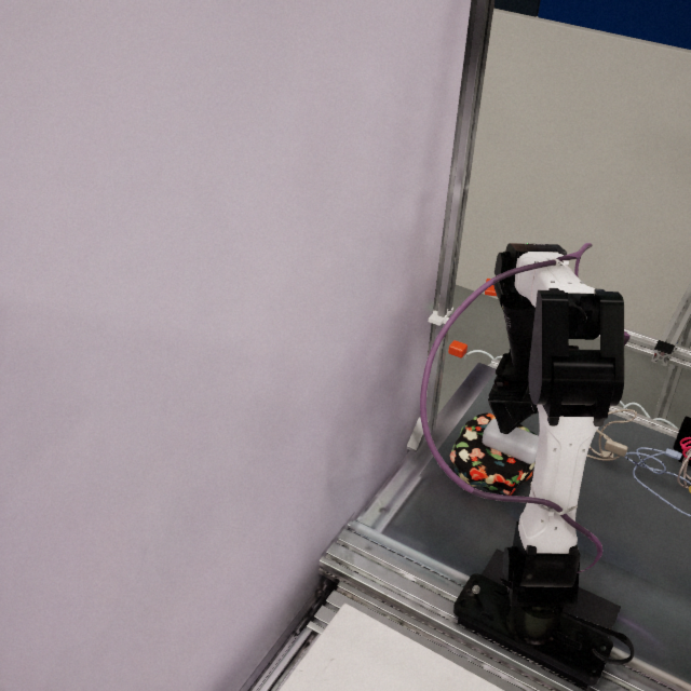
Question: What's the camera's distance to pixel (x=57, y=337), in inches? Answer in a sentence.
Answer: As far as I can tell, pixel (x=57, y=337) is 24.8 inches from the camera.

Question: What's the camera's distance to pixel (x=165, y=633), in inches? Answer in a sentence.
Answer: As far as I can tell, pixel (x=165, y=633) is 36.8 inches from the camera.

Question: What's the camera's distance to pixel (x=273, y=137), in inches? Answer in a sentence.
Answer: As far as I can tell, pixel (x=273, y=137) is 30.7 inches from the camera.

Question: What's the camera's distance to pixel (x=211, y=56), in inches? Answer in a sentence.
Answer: As far as I can tell, pixel (x=211, y=56) is 26.3 inches from the camera.

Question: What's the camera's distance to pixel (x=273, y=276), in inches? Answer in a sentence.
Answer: As far as I can tell, pixel (x=273, y=276) is 34.2 inches from the camera.

